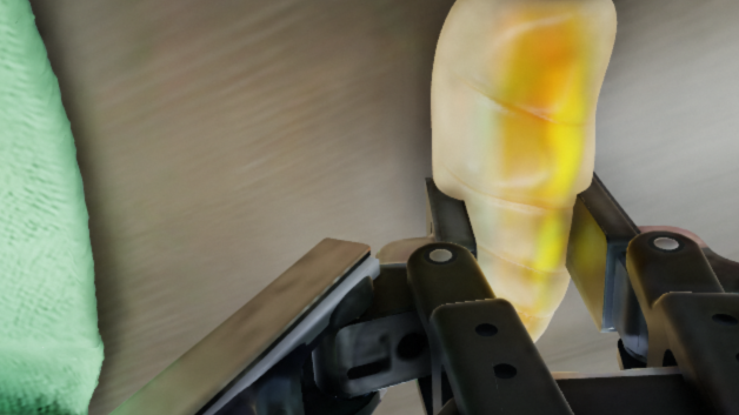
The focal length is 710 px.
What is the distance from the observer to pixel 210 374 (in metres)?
0.092

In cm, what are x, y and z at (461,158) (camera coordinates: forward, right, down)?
(14.5, 1.9, -1.0)

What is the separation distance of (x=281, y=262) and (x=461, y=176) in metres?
0.073

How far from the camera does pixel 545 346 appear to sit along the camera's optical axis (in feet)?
0.748

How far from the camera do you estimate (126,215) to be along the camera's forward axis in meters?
0.189

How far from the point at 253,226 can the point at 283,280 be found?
8.1 centimetres

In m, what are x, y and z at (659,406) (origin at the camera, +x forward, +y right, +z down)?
(0.091, 0.037, 0.025)

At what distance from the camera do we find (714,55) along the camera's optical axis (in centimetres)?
16.2

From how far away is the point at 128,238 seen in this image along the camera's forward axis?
0.194 metres

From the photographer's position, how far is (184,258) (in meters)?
0.200

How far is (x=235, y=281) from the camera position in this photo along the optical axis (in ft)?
0.676

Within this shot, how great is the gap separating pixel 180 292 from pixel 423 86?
9.7 cm

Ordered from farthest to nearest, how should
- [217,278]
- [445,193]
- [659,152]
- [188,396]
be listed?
[217,278], [659,152], [445,193], [188,396]

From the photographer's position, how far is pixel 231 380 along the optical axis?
92 mm

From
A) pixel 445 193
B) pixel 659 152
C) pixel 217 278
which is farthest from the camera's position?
pixel 217 278

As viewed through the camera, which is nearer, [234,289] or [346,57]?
[346,57]

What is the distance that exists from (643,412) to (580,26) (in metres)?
0.070

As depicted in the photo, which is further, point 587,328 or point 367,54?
point 587,328

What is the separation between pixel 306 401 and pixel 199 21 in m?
0.084

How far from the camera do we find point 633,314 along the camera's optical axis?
128 mm

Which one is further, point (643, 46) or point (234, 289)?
point (234, 289)

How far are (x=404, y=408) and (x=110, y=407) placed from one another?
4.02 inches

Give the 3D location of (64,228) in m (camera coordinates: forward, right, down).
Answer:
(0.178, -0.077, 0.005)
